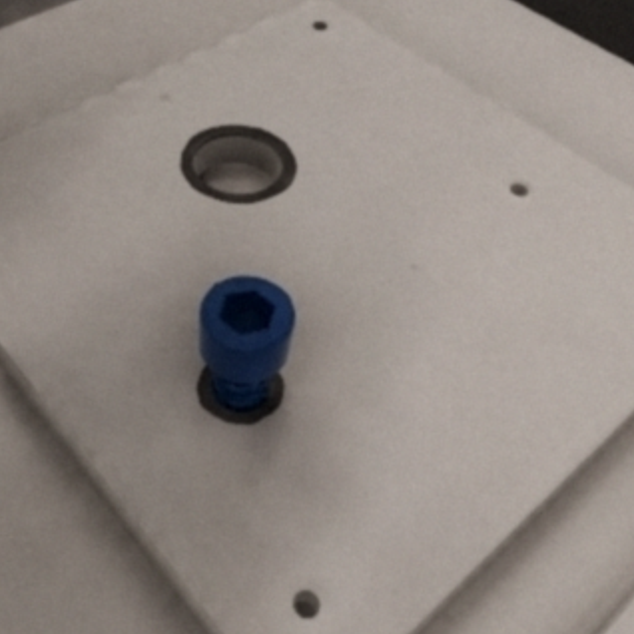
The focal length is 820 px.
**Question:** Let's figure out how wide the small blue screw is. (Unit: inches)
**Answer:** 0.5

